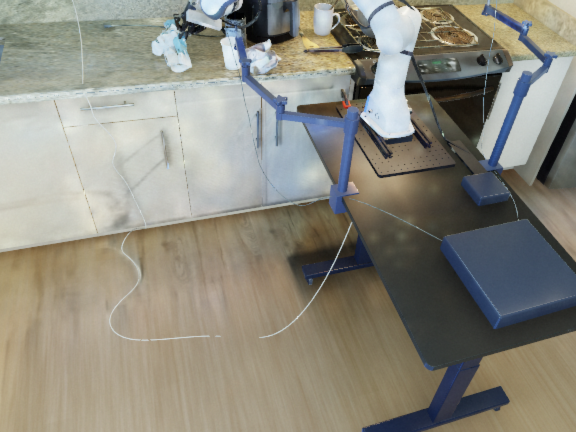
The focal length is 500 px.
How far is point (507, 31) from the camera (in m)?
2.649
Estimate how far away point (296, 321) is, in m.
2.242
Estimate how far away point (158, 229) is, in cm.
256.4
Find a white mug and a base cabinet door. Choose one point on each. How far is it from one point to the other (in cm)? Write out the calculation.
White mug: at (324, 28), depth ≈ 235.9 cm
Base cabinet door: at (160, 152), depth ≈ 219.3 cm
Difference across the image ≈ 93.1 cm
Depth difference = 235.9 − 219.3 = 16.6 cm
Total distance = √(difference across the image² + depth difference²) = √(93.1² + 16.6²) = 94.6 cm
